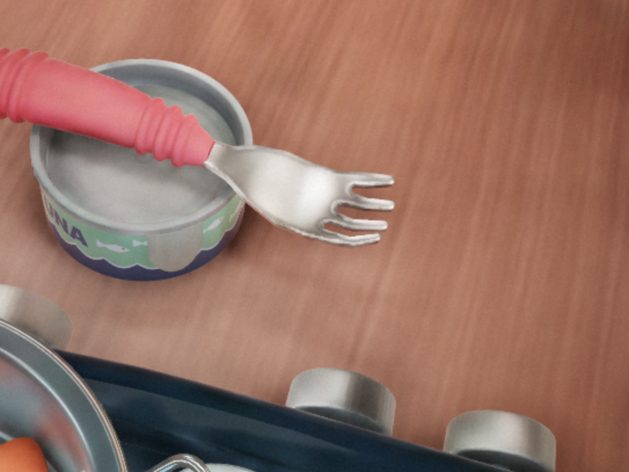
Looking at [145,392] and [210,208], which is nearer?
[145,392]

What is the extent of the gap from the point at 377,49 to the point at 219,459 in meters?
0.191

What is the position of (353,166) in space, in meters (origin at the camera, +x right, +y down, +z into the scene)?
(0.013, -0.024, 0.338)

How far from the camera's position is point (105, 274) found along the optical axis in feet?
0.989

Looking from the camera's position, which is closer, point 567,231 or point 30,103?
point 30,103

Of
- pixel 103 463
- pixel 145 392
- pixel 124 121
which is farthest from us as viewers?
pixel 124 121

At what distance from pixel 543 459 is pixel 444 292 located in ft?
0.253

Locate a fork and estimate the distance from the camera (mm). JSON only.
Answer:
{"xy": [261, 180], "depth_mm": 285}

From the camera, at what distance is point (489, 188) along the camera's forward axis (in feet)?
1.113

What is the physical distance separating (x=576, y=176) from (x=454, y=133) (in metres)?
0.044

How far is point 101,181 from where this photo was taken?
0.296 metres

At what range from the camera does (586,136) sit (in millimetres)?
358

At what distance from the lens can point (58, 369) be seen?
0.627 ft

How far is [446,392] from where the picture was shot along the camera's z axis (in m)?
0.294

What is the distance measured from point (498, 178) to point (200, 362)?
0.124m

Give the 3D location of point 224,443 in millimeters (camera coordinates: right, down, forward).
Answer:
(-21, 48, 230)

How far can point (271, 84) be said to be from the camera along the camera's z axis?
355mm

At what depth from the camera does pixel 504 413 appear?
25.2 centimetres
